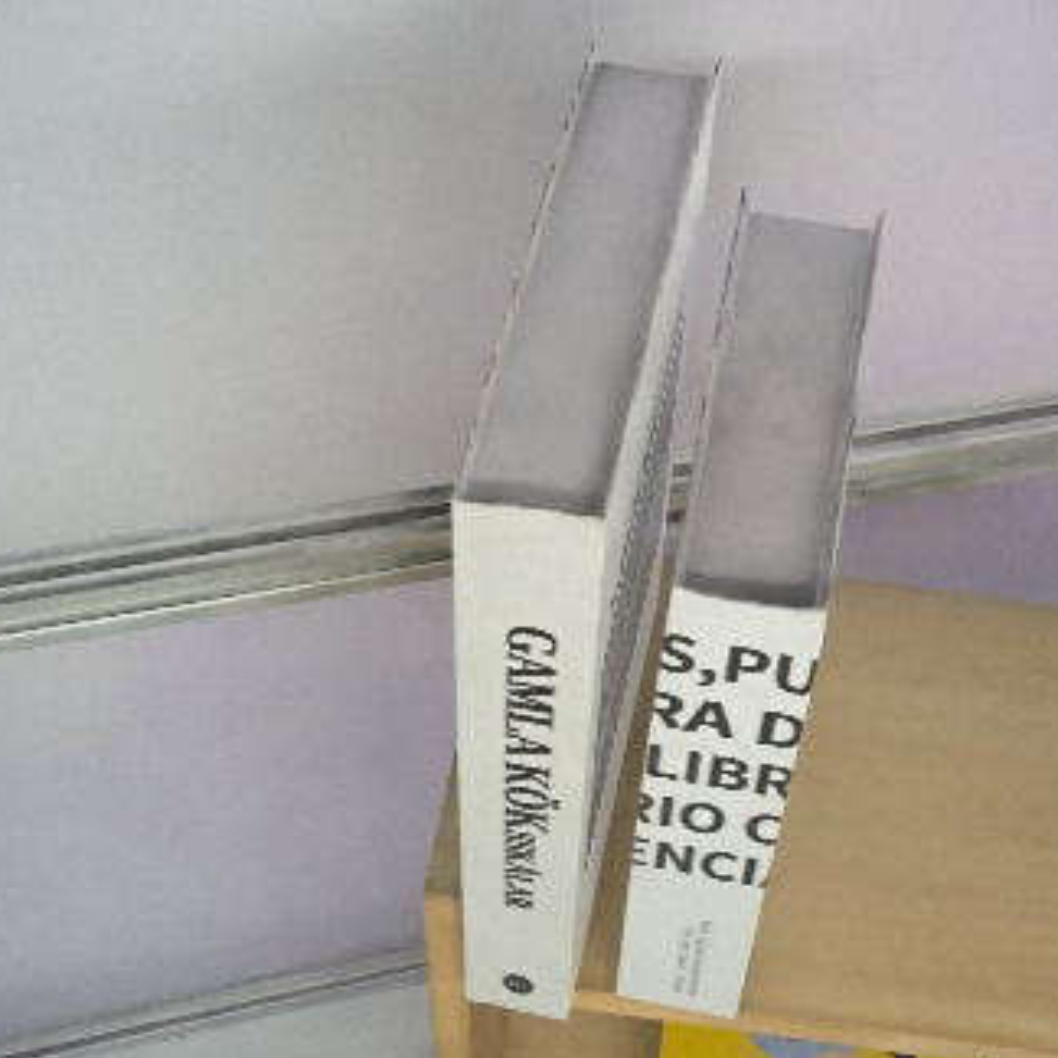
In reality, the white book at pixel x=726, y=700 is 3.7 centimeters wide.
The object referred to as the white book at pixel x=726, y=700 is roughly 25.3 centimeters long.
